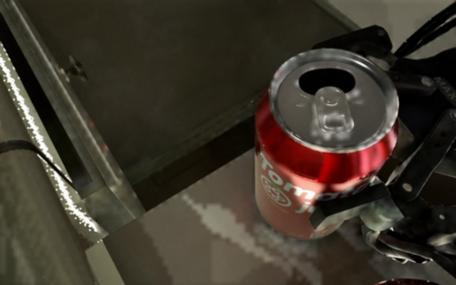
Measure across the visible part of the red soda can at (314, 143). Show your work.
Physical size ≈ 6.2 cm
Edge pixels: (254, 143), (396, 143)
Size in pixels = 396 - 254 = 142 px
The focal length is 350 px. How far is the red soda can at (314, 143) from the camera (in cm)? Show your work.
Distance from the camera = focal length · physical size / size in pixels = 350 · 6.2 / 142 = 15.3 cm
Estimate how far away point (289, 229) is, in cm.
22.1
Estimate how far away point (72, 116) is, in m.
0.279
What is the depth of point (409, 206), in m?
0.172
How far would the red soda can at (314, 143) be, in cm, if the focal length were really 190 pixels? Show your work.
Distance from the camera = focal length · physical size / size in pixels = 190 · 6.2 / 142 = 8.3 cm
